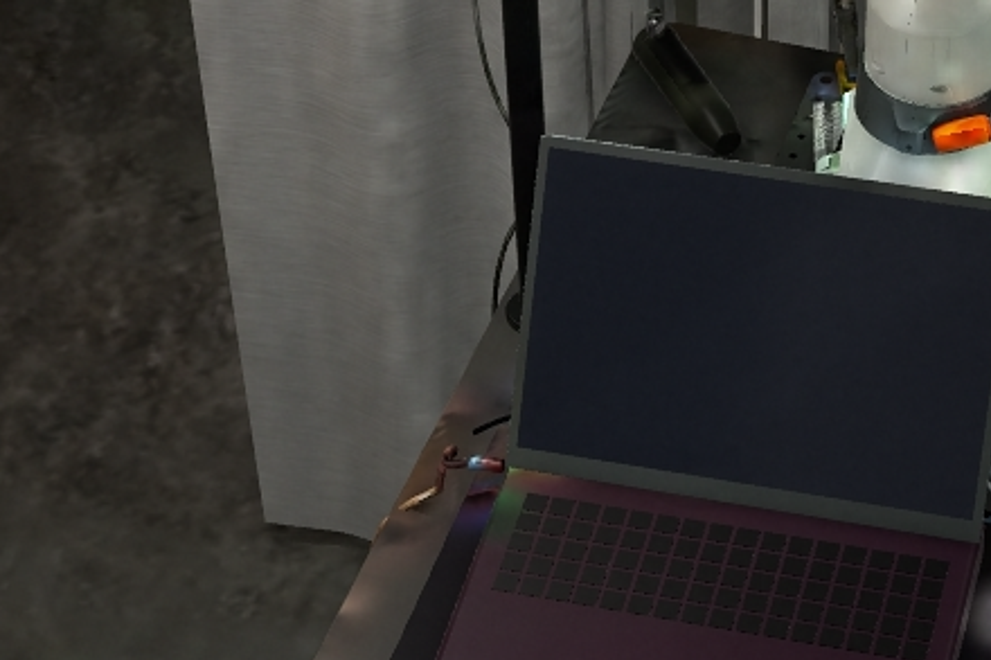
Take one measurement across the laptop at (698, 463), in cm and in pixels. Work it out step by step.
True size ~ 33.9 cm
Endpoints: (509, 429), (983, 515)
Size in the image = sqrt((983 - 509)**2 + (515 - 429)**2) = 482 px
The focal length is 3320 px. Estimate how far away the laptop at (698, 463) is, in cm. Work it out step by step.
Depth = focal length * true size / size in the image = 3320 * 33.9 / 482 = 233.5 cm
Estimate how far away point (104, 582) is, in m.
3.737
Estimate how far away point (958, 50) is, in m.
2.503
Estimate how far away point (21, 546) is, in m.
3.777
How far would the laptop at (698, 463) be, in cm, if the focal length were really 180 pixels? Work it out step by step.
Depth = focal length * true size / size in the image = 180 * 33.9 / 482 = 12.7 cm
